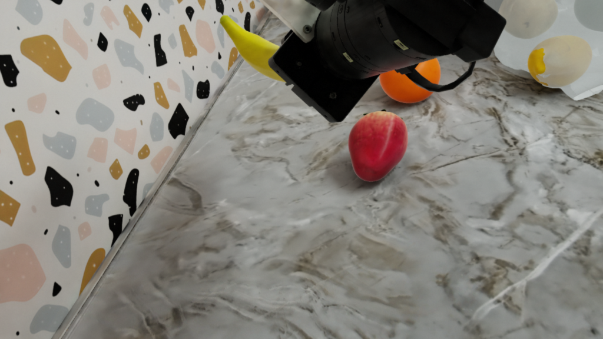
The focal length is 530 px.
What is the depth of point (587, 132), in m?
0.507
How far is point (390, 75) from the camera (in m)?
0.611
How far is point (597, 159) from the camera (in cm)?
47.3
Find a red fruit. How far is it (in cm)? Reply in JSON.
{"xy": [378, 155], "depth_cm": 50.2}
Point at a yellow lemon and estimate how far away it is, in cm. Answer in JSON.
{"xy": [534, 70], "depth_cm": 56.3}
